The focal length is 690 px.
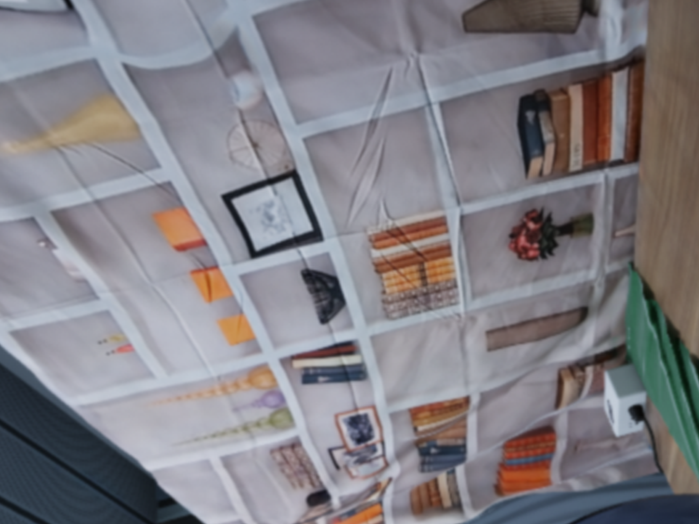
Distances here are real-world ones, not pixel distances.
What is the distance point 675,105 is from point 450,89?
229 millimetres

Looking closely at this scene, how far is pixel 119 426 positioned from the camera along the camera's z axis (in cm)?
109.4

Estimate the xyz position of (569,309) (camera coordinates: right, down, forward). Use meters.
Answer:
(0.335, 0.072, 1.030)

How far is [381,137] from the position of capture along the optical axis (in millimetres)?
775

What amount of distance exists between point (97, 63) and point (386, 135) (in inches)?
12.12

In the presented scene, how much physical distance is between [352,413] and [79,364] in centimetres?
43.8

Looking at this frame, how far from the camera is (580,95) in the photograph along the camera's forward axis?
29.89 inches

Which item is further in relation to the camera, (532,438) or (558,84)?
(532,438)

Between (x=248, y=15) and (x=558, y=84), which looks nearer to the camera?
(x=248, y=15)

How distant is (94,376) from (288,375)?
279 mm

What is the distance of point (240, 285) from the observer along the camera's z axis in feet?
3.00

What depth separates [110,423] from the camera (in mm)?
1089

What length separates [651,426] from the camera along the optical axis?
3.778ft

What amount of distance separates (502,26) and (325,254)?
14.09 inches

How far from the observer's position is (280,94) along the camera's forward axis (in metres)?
0.72

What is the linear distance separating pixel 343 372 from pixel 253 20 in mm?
577

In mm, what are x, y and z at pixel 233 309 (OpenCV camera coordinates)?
(-158, 65, 947)

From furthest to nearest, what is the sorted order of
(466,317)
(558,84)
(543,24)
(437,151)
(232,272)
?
1. (466,317)
2. (232,272)
3. (437,151)
4. (558,84)
5. (543,24)

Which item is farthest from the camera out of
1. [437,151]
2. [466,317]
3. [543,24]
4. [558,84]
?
[466,317]

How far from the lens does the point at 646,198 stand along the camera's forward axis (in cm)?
84.0

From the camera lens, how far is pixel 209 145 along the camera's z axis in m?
0.76

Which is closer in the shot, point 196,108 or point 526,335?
point 196,108

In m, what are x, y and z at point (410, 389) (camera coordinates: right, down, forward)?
(0.100, 0.210, 1.121)
